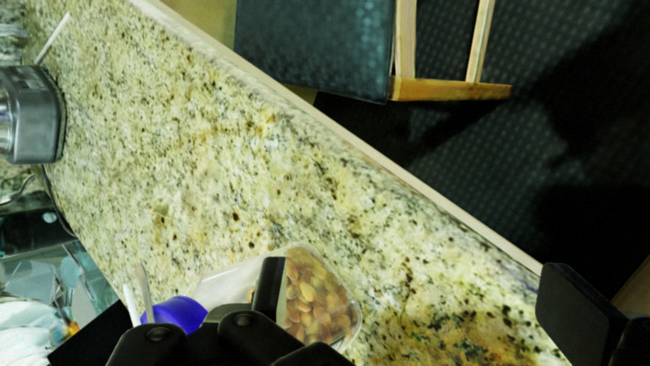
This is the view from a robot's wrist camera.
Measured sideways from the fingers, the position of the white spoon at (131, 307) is 0.194 m left.
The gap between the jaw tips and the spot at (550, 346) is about 0.238 m.
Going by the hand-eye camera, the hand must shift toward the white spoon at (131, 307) down.
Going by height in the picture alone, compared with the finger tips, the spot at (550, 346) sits lower.
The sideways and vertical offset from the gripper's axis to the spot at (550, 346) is 0.137 m right and 0.129 m down.
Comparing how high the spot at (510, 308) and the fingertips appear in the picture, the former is lower.
